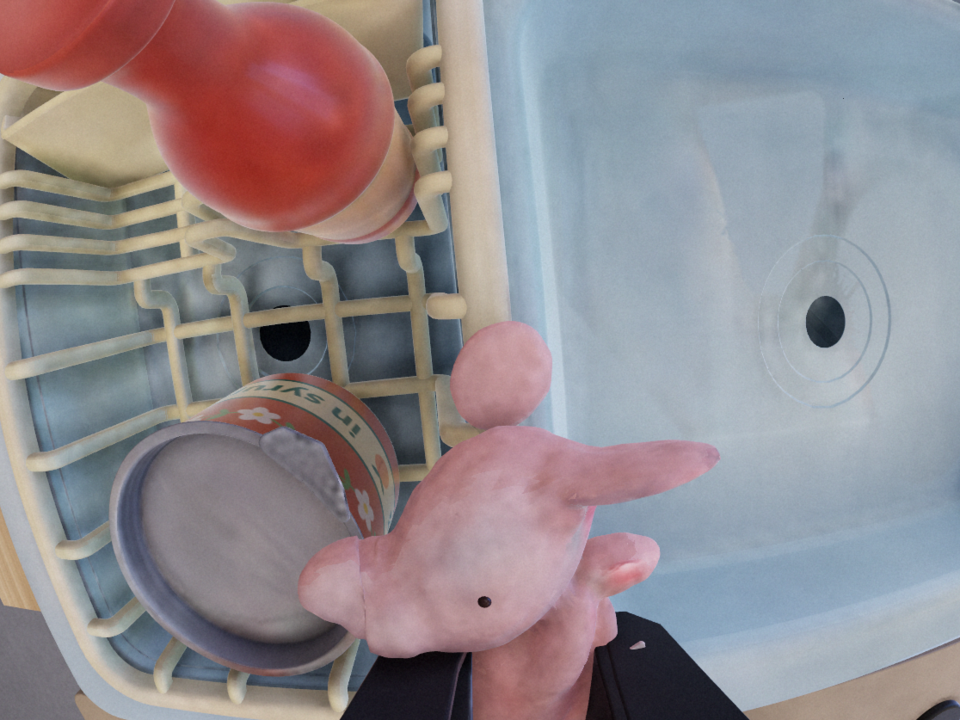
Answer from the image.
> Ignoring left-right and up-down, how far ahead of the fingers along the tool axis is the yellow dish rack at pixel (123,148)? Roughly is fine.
about 5 centimetres
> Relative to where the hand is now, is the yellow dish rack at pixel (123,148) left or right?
left
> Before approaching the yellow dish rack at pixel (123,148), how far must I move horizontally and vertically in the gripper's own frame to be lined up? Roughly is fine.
left: 10 centimetres; up: 11 centimetres
